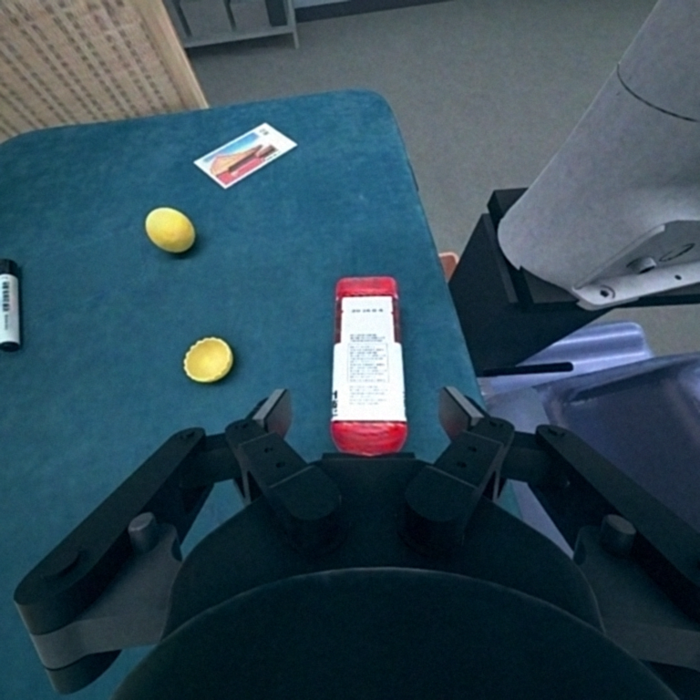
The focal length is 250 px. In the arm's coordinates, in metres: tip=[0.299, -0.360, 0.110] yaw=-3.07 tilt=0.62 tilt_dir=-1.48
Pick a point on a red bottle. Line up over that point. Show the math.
Red bottle: pixel (370, 365)
Where the gripper would land: (364, 410)
Gap right in the picture ≈ 0.007 m
Gap up in the picture ≈ 0.036 m
Picture right, in the arm's axes = (cos(yaw), sin(yaw)) = (cos(-3.07), sin(-3.07)) = (-0.997, -0.072)
Picture up, in the arm's axes = (-sin(yaw), cos(yaw)) = (0.072, -0.997)
Move = gap right * picture right + gap up * picture up = 0.007 * (-0.997, -0.072) + 0.036 * (0.072, -0.997) = (-0.004, -0.036) m
Target = tip + move = (0.299, -0.360) + (-0.004, -0.036) = (0.295, -0.396) m
Distance to move = sqrt((-0.004)^2 + (-0.036)^2) = 0.036 m
Lined up to begin with (within 0.02 m)? 0.036 >= 0.02, so no
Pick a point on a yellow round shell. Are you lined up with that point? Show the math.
Yellow round shell: pixel (213, 366)
Where the gripper would land: (364, 410)
Gap right in the picture ≈ -0.161 m
Gap up in the picture ≈ 0.058 m
Picture right, in the arm's axes = (cos(yaw), sin(yaw)) = (cos(-3.07), sin(-3.07)) = (-0.997, -0.072)
Picture up, in the arm's axes = (-sin(yaw), cos(yaw)) = (0.072, -0.997)
Move = gap right * picture right + gap up * picture up = -0.161 * (-0.997, -0.072) + 0.058 * (0.072, -0.997) = (0.165, -0.046) m
Target = tip + move = (0.299, -0.360) + (0.165, -0.046) = (0.464, -0.406) m
Distance to move = sqrt(0.165^2 + (-0.046)^2) = 0.171 m
Lined up (within 0.02 m)? 0.171 >= 0.02, so no
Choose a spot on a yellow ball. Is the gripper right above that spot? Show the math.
Yellow ball: pixel (170, 223)
Where the gripper would land: (364, 410)
Gap right in the picture ≈ -0.224 m
Gap up in the picture ≈ 0.226 m
Picture right, in the arm's axes = (cos(yaw), sin(yaw)) = (cos(-3.07), sin(-3.07)) = (-0.997, -0.072)
Picture up, in the arm's axes = (-sin(yaw), cos(yaw)) = (0.072, -0.997)
Move = gap right * picture right + gap up * picture up = -0.224 * (-0.997, -0.072) + 0.226 * (0.072, -0.997) = (0.240, -0.209) m
Target = tip + move = (0.299, -0.360) + (0.240, -0.209) = (0.539, -0.569) m
Distance to move = sqrt(0.240^2 + (-0.209)^2) = 0.318 m
Lined up (within 0.02 m)? 0.318 >= 0.02, so no
